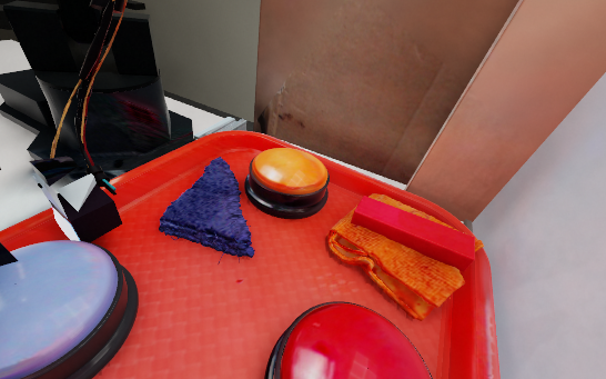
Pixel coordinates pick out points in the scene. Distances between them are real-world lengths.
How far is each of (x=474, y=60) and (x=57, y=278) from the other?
34.5 cm

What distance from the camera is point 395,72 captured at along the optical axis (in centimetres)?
28.5

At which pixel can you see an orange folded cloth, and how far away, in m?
(394, 266), 0.183 m

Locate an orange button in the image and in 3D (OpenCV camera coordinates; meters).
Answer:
[293, 186], at (-0.009, -0.002, 0.215)

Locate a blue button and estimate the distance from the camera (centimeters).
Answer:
(84, 293), 11.1 centimeters

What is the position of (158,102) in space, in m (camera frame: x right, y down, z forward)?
(-0.149, -0.088, 0.258)

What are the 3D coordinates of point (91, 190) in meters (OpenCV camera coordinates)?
(-0.126, 0.001, 0.145)

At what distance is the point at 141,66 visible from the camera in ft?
0.787

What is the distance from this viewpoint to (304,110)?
346 millimetres

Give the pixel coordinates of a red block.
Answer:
[457,249]

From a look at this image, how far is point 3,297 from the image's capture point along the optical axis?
9.7cm

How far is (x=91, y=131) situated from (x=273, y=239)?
19.4cm

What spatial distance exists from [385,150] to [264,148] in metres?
0.149

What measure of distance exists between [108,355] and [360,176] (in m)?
0.237

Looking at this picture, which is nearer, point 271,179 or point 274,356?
point 274,356

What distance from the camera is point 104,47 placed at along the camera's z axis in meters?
1.353

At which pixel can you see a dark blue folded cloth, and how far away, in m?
(203, 219), 0.188 m

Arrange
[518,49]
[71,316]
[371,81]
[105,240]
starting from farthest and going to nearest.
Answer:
[371,81] → [518,49] → [105,240] → [71,316]

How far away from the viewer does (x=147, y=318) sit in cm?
13.9

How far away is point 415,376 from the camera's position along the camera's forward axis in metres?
0.114

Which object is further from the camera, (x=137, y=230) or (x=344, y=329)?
(x=137, y=230)

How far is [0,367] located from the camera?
8.7 cm
